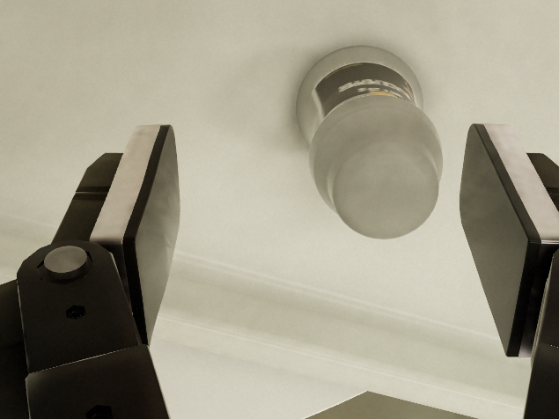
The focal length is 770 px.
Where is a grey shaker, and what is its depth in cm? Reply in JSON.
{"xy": [365, 90], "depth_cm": 22.9}
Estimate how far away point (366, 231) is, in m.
0.20
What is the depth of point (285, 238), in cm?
28.5
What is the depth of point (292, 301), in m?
0.29
